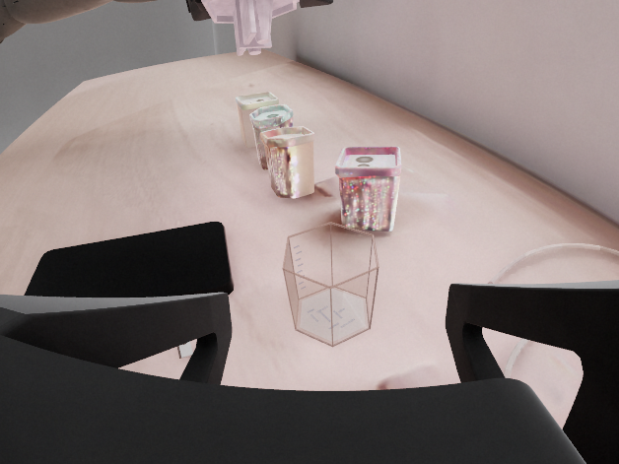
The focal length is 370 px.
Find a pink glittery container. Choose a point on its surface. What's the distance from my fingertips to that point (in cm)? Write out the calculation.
Where the fingertips would meet: at (338, 313), depth ≈ 10.1 cm
Pink glittery container: at (359, 202), depth ≈ 23.8 cm
Forward = object depth - fingertip depth = 23.8 - 10.1 = 13.7 cm
Right of the fingertips ≈ 1.6 cm
Down from the fingertips ≈ -2.6 cm
Distance = √(forward² + right² + down²) = √(13.7² + 1.6² + (-2.6)²) = 14.0 cm
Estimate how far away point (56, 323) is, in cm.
3.3
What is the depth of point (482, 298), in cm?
7.6
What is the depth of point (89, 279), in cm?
19.2
